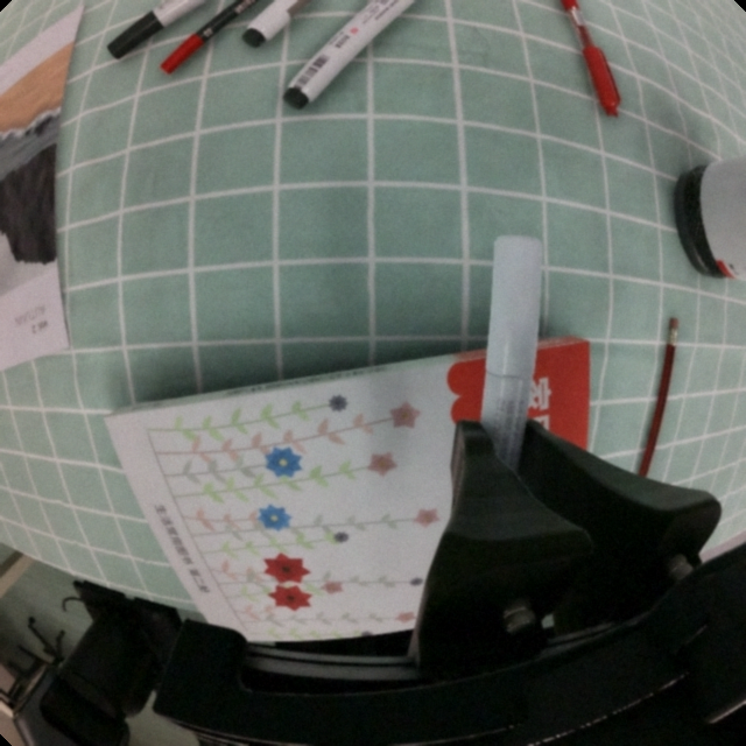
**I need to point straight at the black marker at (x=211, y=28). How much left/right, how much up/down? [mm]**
left 133 millimetres, up 202 millimetres

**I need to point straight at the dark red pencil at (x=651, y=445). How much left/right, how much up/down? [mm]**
right 157 millimetres, down 57 millimetres

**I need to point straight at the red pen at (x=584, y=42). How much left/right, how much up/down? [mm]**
right 95 millimetres, up 214 millimetres

